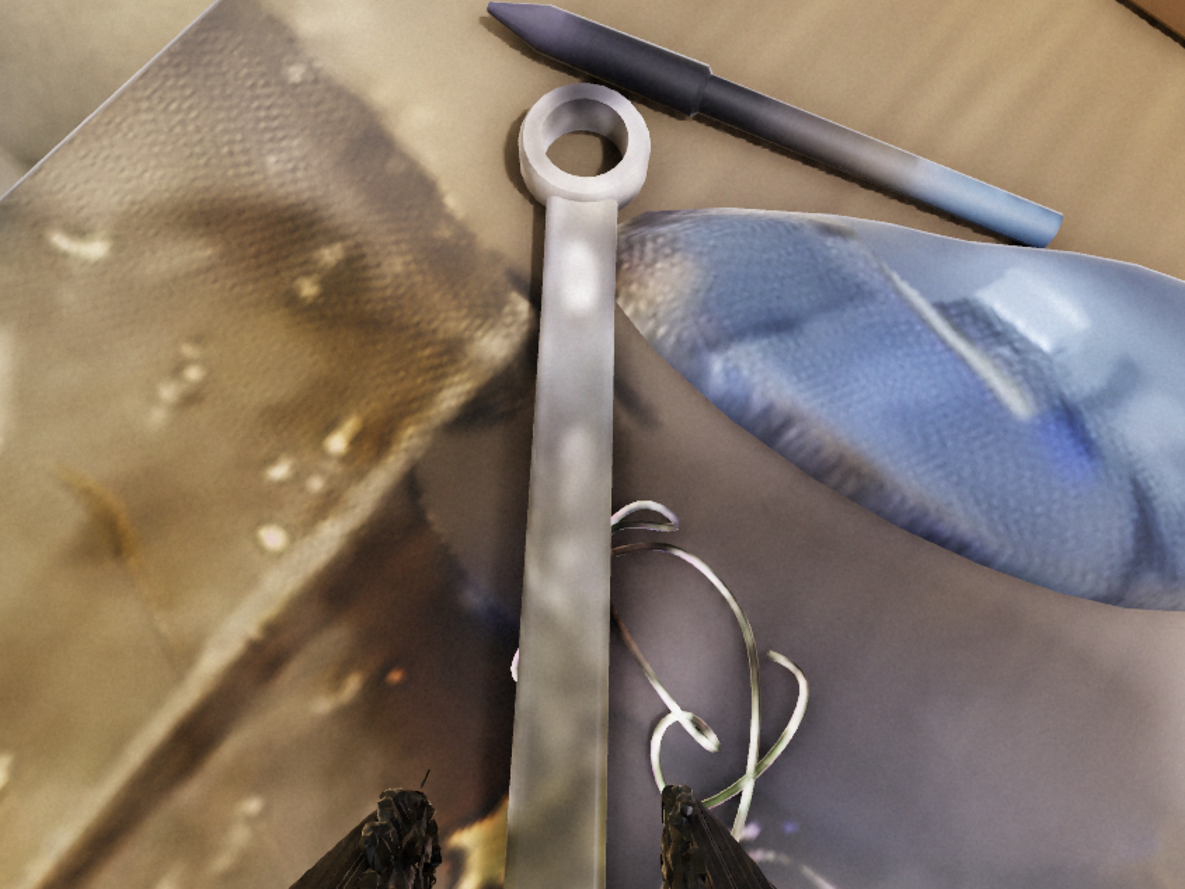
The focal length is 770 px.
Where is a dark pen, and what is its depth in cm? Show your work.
Pixel: (574, 49)
Edge pixels: (488, 6), (1055, 233)
Size in the image = √((1055 − 488)² + (233 − 6)²) = 611 px
Real size ≈ 12.5 cm
Distance = focal length × real size / size in the image = 770 × 12.5 / 611 = 15.8 cm
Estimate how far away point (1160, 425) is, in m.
0.142
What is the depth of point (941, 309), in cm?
14.6
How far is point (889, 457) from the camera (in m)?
0.141
